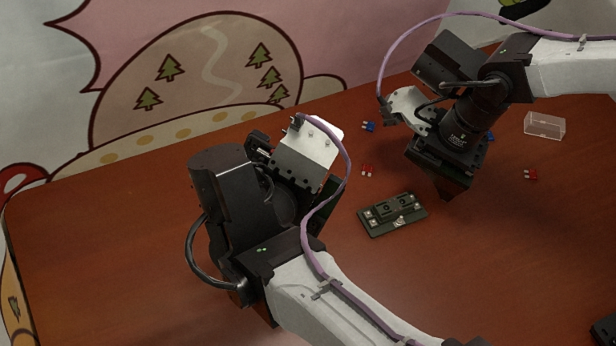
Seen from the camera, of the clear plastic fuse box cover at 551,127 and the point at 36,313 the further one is the clear plastic fuse box cover at 551,127.
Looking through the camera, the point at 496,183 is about 1075 mm away.
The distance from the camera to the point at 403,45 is 1118 mm.
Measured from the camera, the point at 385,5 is 996 mm away.
